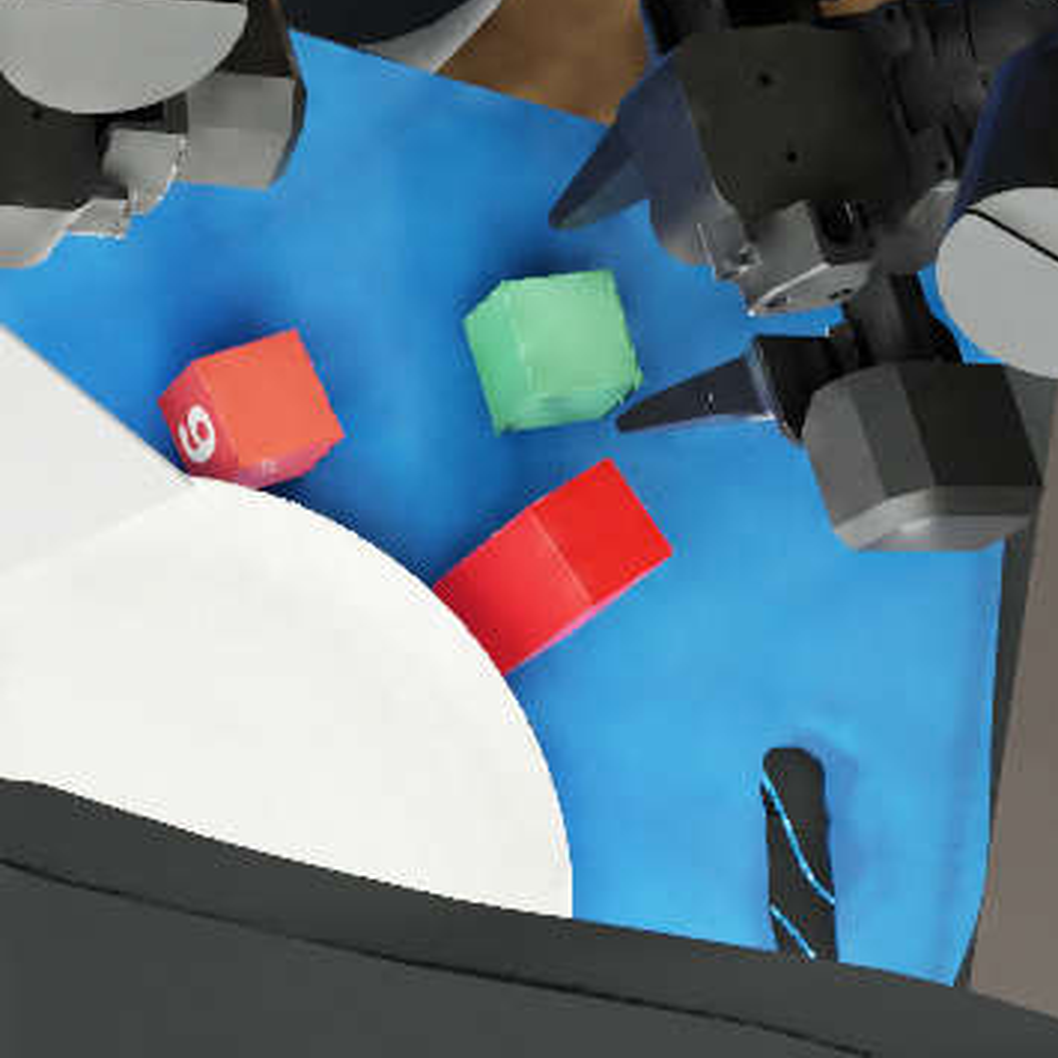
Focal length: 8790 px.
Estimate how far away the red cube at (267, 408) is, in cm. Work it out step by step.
Physical size ≈ 3.9 cm
Edges: (179, 448), (321, 384)
Size in the image = √((321 - 179)² + (448 - 384)²) = 156 px
Depth = focal length · physical size / size in the image = 8790 · 3.9 / 156 = 219.8 cm
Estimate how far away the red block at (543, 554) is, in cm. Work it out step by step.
Physical size ≈ 3.1 cm
Edges: (516, 517), (590, 616)
Size in the image = √((590 - 516)² + (616 - 517)²) = 124 px
Depth = focal length · physical size / size in the image = 8790 · 3.1 / 124 = 219.8 cm
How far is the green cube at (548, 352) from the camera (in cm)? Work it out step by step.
Physical size ≈ 3.9 cm
Edges: (480, 373), (628, 329)
Size in the image = √((628 - 480)² + (373 - 329)²) = 154 px
Depth = focal length · physical size / size in the image = 8790 · 3.9 / 154 = 222.6 cm
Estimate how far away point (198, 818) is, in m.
2.15
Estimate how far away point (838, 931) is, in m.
2.23
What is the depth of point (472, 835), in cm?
218.2
